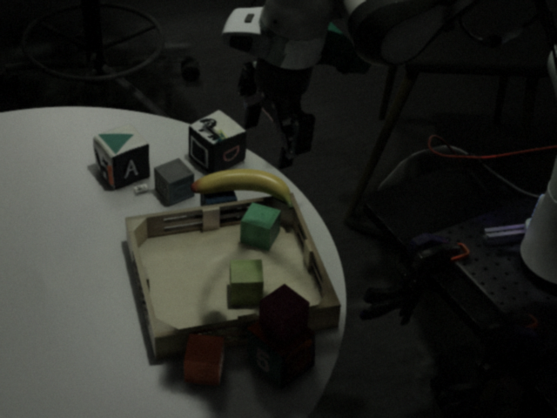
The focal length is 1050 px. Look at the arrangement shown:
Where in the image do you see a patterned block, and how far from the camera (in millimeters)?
(269, 348), 1557 millimeters

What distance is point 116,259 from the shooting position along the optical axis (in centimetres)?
179.2

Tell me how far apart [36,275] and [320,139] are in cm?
162.9

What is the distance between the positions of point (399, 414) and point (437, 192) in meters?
0.755

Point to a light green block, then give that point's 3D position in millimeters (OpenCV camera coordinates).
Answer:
[241, 287], at (-60, 127, 1694)

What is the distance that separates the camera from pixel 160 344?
5.280ft

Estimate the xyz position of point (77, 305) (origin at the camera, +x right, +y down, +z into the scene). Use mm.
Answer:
(-328, 157, 1711)

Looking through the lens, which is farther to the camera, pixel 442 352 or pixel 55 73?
pixel 55 73

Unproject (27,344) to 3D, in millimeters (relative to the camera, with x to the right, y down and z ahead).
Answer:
(-393, 212, 1644)

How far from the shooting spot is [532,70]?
2764mm

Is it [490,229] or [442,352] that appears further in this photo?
[442,352]

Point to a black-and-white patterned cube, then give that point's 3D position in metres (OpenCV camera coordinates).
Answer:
[229,144], at (-0.091, -0.120, 1.940)

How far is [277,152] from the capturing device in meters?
3.202

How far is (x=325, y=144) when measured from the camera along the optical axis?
3.241 metres

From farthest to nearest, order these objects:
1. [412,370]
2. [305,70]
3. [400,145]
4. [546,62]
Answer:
1. [400,145]
2. [546,62]
3. [412,370]
4. [305,70]

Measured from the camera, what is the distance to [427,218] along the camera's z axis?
1.875 meters

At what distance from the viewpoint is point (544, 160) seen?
201.3 cm

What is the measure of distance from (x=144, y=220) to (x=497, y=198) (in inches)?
25.36

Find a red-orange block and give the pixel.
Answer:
(201,369)

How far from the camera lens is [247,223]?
179.3 cm

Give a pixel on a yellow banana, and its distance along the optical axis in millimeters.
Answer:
[277, 190], 1824 millimeters

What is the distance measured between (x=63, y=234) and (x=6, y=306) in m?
0.185
